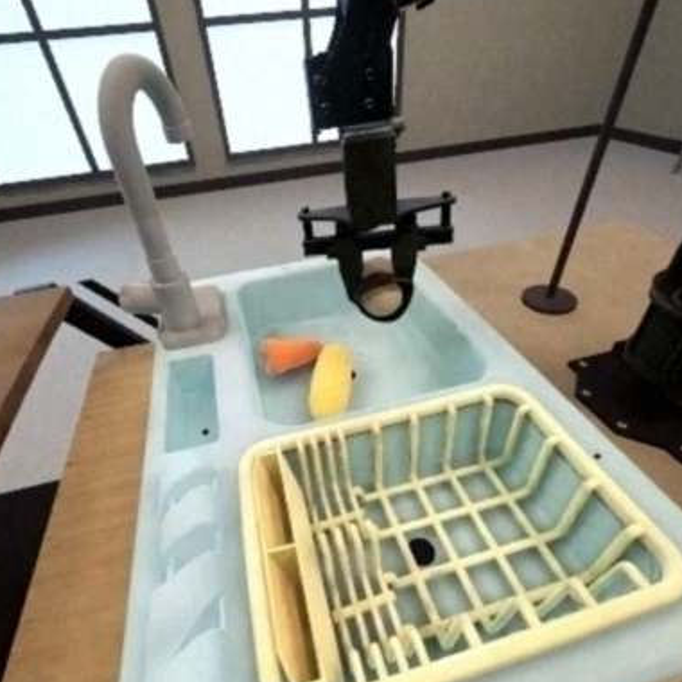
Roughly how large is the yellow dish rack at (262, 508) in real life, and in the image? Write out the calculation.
Real span ≈ 18.2 cm
Edge pixels: (249, 599), (609, 479)
Span in pixels = √((609 - 249)² + (599 - 479)²) = 379 px
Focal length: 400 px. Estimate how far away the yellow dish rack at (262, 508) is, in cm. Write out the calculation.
Distance from the camera = focal length × real span / span in pixels = 400 × 18.2 / 379 = 19.2 cm
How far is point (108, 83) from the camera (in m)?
0.232
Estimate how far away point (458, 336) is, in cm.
31.6
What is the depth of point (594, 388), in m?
0.456
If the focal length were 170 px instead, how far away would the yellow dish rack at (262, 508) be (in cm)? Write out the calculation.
Distance from the camera = focal length × real span / span in pixels = 170 × 18.2 / 379 = 8.2 cm
